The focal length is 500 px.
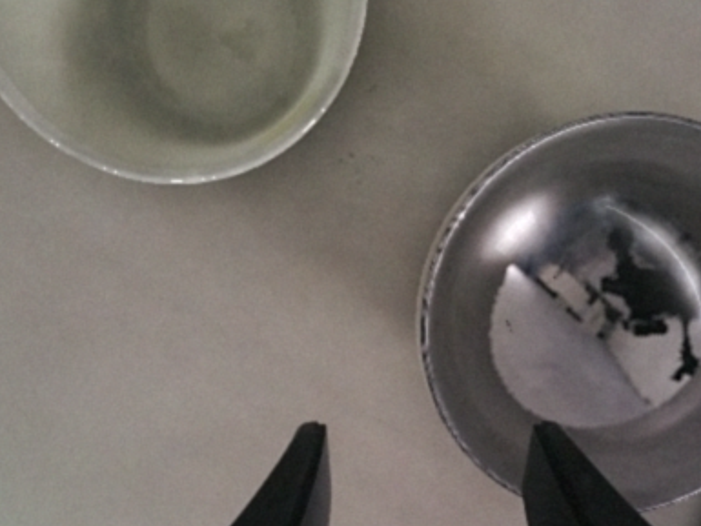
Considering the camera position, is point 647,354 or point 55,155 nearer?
point 647,354

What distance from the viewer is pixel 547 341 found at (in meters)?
0.217

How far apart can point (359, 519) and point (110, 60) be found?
228 millimetres

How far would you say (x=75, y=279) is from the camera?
0.772 feet

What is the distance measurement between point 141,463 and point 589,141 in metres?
0.238

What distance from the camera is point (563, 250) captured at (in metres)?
0.213

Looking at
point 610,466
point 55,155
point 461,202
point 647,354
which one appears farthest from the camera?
point 55,155

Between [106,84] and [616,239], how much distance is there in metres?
0.217

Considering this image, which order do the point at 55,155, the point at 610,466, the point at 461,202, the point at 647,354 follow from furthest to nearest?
the point at 55,155
the point at 647,354
the point at 610,466
the point at 461,202

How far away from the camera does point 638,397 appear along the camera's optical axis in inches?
7.89

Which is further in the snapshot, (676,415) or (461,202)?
(676,415)

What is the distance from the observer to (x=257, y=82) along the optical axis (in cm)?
21.9

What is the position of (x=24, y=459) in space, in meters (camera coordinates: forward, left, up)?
(0.242, 0.150, -0.092)

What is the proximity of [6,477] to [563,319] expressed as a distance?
268mm

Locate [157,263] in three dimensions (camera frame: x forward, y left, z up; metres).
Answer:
(0.233, 0.084, -0.001)

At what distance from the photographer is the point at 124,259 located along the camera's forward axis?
9.20 inches

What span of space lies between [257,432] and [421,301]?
121 mm

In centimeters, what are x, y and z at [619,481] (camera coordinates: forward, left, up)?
(17.6, -10.4, -8.4)

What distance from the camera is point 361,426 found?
23.3 cm

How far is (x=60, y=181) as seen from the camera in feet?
0.764

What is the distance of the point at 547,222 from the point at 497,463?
0.333 ft

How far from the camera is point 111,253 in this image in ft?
0.767
